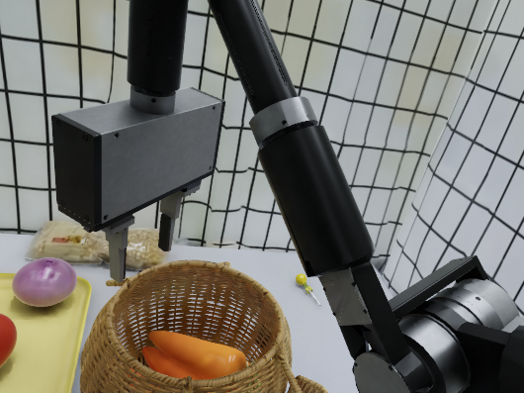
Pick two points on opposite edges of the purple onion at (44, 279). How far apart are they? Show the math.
Real span ≈ 6.9 cm
Edge pixels: (44, 258), (44, 306)
Apparent span = 306 - 258 = 48 px
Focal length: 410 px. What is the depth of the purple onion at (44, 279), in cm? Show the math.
Depth = focal length * real span / apparent span = 410 * 6.9 / 48 = 58.9 cm
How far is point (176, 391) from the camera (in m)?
0.394
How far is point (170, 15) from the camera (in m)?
0.301
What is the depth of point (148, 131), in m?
0.328
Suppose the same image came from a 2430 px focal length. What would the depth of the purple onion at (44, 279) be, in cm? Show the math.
Depth = focal length * real span / apparent span = 2430 * 6.9 / 48 = 349.3 cm
